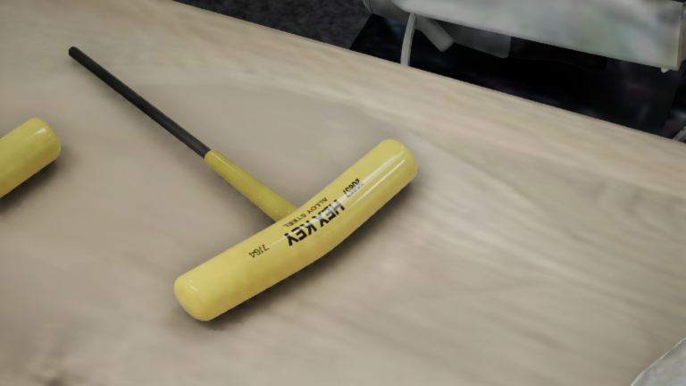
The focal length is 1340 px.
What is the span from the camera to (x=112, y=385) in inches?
13.20

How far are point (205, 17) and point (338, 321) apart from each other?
13.3cm

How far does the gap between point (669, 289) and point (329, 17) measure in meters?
1.460

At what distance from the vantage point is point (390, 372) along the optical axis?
1.109 feet

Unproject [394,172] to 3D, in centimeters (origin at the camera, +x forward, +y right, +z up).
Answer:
(37.2, 1.4, 0.6)

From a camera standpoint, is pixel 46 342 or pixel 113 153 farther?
pixel 113 153

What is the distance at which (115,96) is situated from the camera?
41.0cm

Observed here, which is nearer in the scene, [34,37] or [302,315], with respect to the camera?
[302,315]

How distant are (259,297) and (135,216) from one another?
0.153ft

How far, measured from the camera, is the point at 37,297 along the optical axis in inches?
13.97

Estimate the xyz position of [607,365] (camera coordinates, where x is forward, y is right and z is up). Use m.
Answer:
(0.340, 0.067, -0.044)

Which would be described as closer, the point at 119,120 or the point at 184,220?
the point at 184,220

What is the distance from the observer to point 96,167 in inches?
15.30

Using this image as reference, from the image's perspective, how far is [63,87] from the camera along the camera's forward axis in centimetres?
41.3

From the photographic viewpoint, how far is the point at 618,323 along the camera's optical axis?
1.145 ft

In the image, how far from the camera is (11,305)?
13.90 inches

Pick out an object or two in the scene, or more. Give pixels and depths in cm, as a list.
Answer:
- hex key (326,227): 35.7 cm

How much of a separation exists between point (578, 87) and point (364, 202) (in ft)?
0.796
